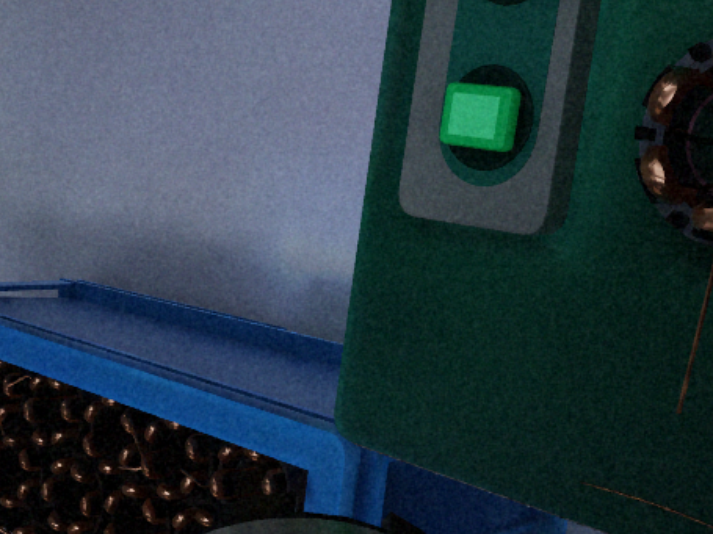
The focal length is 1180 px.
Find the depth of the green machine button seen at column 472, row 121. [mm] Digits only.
254
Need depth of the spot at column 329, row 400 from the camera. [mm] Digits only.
479
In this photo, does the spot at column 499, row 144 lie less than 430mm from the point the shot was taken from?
yes
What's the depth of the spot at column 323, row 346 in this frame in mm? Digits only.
579
